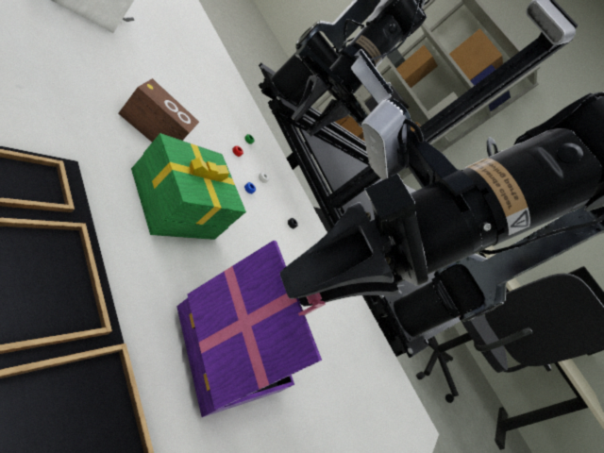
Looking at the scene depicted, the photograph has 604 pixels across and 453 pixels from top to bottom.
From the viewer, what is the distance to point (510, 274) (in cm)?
54.8

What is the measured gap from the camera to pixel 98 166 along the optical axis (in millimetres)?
380

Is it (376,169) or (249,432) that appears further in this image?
(249,432)

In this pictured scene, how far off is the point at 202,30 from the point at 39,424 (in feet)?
2.69

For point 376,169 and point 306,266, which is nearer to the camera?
point 306,266

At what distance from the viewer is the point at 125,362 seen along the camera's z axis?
0.28 m

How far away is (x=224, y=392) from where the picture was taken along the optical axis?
29.6cm

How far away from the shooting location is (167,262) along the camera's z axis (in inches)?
14.88

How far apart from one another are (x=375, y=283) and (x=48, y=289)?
246 mm

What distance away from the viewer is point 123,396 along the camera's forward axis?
27.0cm

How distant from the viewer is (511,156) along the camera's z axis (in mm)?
235

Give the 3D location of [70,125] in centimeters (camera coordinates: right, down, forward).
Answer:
(-24.4, -10.6, 38.2)

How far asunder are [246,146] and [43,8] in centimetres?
33.0

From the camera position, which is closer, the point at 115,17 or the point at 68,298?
the point at 68,298

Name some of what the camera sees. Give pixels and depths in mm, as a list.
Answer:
- wooden box [165,119]: 447 mm
- green box [143,182]: 395 mm
- case [232,356]: 300 mm

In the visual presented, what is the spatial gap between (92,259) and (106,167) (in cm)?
12.6

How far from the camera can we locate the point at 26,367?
232 mm

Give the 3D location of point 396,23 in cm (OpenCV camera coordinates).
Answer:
(14.6, -31.2, 55.5)
